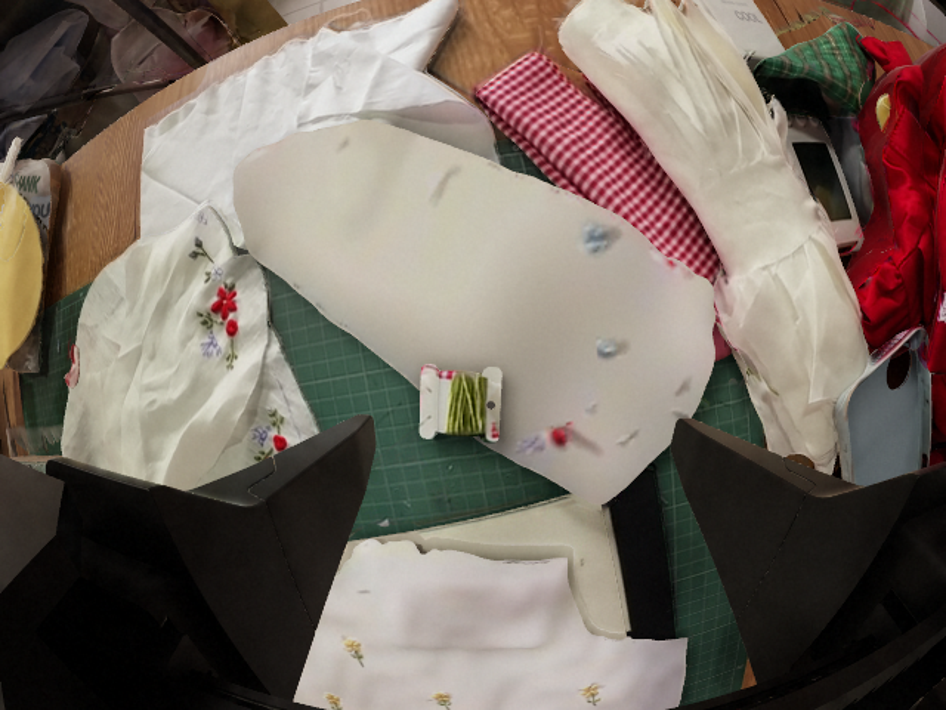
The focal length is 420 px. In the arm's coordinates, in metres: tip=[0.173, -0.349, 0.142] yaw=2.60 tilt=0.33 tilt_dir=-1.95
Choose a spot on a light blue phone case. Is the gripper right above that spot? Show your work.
Light blue phone case: pixel (883, 429)
Spot straight below the gripper: (519, 398)
Gap right in the picture ~ 0.223 m
Gap up in the picture ~ -0.020 m
Picture right, in the arm's axes = (cos(yaw), sin(yaw)) = (cos(2.60), sin(2.60)) = (-0.857, 0.516)
Picture up, in the arm's axes = (-sin(yaw), cos(yaw)) = (-0.516, -0.857)
Move = gap right * picture right + gap up * picture up = 0.223 * (-0.857, 0.516) + (-0.020) * (-0.516, -0.857) = (-0.181, 0.132) m
Goal = tip + move = (0.173, -0.349) + (-0.181, 0.132) = (-0.008, -0.217) m
Distance to move = sqrt((-0.181)**2 + 0.132**2) = 0.224 m
Lined up (within 0.02 m)? 0.224 >= 0.02, so no
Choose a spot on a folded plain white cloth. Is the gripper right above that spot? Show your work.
Folded plain white cloth: pixel (210, 148)
Spot straight below the gripper: (519, 398)
Gap right in the picture ~ -0.206 m
Gap up in the picture ~ 0.158 m
Picture right, in the arm's axes = (cos(yaw), sin(yaw)) = (cos(2.60), sin(2.60)) = (-0.857, 0.516)
Picture up, in the arm's axes = (-sin(yaw), cos(yaw)) = (-0.516, -0.857)
Move = gap right * picture right + gap up * picture up = -0.206 * (-0.857, 0.516) + 0.158 * (-0.516, -0.857) = (0.095, -0.242) m
Goal = tip + move = (0.173, -0.349) + (0.095, -0.242) = (0.268, -0.591) m
Distance to move = sqrt(0.095**2 + (-0.242)**2) = 0.260 m
Lined up (within 0.02 m)? 0.260 >= 0.02, so no
